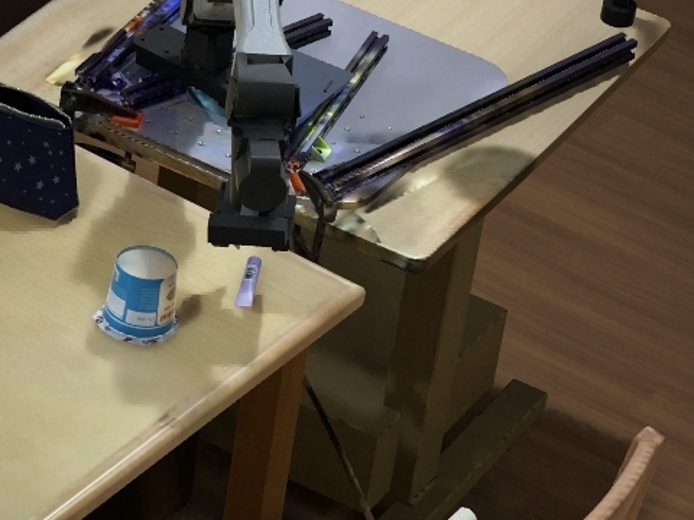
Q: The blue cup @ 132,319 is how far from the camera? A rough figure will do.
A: 431cm.
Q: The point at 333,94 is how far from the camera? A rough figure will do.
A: 480cm.
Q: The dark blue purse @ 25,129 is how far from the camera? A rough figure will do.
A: 447cm.
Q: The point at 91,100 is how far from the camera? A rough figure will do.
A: 471cm.
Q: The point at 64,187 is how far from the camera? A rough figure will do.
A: 448cm.
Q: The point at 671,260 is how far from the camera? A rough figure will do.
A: 601cm.
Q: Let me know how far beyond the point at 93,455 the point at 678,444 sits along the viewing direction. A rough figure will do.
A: 146cm.
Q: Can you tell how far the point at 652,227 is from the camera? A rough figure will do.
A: 608cm.
